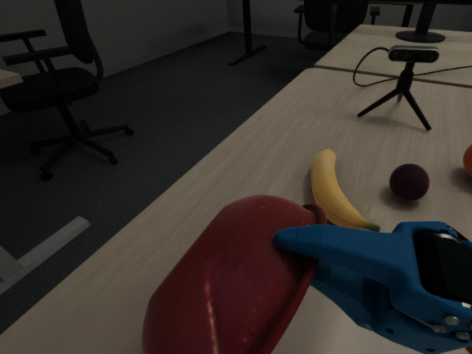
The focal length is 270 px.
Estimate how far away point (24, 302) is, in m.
1.041
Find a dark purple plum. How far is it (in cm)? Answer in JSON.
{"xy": [407, 181], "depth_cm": 37.5}
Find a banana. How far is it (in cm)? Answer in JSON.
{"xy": [338, 214], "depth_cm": 34.8}
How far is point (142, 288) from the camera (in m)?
0.302
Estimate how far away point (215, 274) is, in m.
0.134
